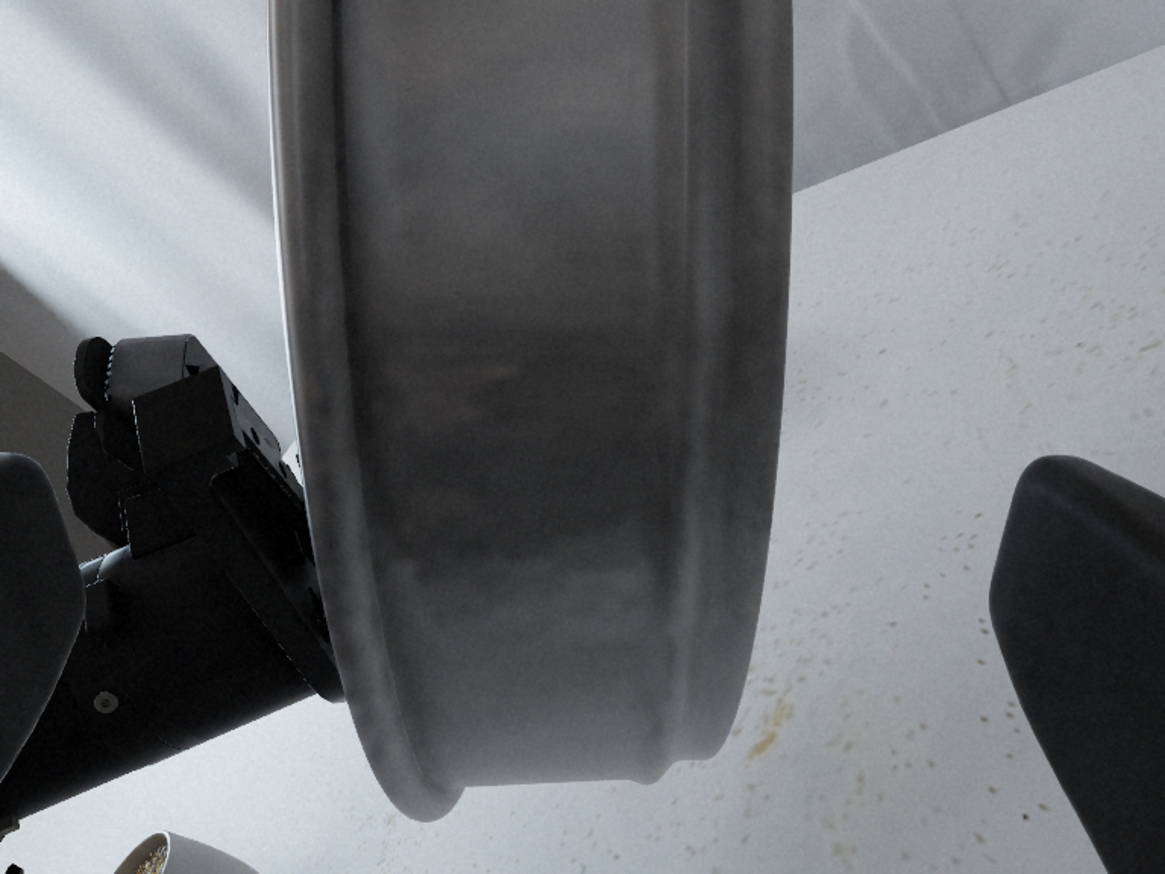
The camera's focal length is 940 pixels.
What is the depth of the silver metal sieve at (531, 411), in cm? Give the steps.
Real size ≈ 4.8 cm
Opposite edges: (293, 411), (782, 411)
Size in pixels = 782 − 293 = 489 px
Distance = focal length × real size ÷ size in pixels = 940 × 4.8 ÷ 489 = 9.2 cm
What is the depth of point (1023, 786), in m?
0.285
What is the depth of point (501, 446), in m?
0.093
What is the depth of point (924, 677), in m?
0.334
